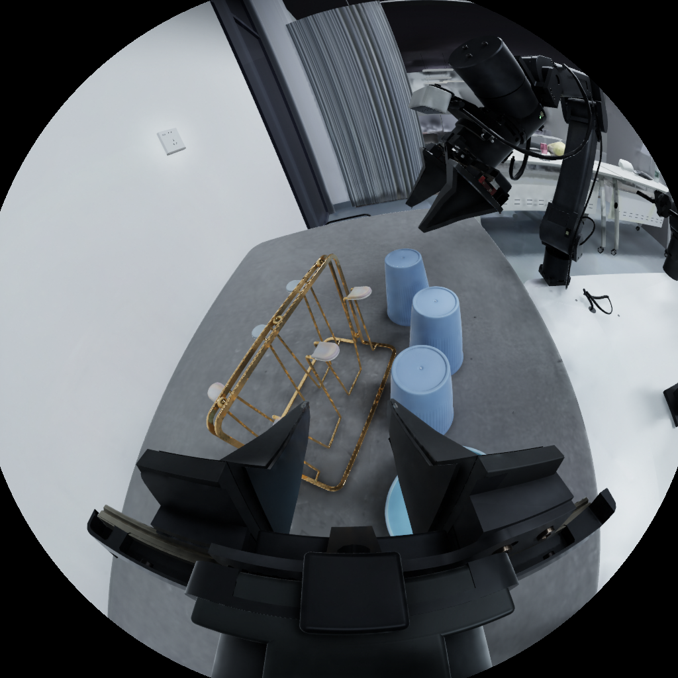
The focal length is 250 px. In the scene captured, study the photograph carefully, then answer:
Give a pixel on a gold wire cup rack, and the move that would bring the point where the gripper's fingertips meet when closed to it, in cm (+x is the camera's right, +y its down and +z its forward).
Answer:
[322,351], offset (-2.0, -2.6, 10.1)

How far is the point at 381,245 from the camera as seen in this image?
0.606 meters

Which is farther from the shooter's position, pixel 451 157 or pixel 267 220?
pixel 267 220

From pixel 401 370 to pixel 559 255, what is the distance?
1.312ft

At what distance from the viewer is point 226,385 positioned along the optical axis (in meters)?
0.189

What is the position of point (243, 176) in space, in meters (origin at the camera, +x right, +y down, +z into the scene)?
(-0.396, -0.677, 0.835)

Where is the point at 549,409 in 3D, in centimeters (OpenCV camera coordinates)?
(27.7, 9.3, 23.8)

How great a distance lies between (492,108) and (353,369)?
387 millimetres

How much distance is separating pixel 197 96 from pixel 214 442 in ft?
3.692

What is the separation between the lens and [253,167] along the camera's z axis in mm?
902

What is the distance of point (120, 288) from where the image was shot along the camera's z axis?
387mm

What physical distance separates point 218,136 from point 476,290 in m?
1.022

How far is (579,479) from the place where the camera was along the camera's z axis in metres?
0.163

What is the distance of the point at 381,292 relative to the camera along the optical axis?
482mm

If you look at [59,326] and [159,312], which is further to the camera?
[159,312]

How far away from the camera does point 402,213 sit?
72.0 centimetres

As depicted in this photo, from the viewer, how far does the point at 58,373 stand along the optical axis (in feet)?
0.781

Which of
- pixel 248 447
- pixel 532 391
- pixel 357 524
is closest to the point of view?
pixel 248 447
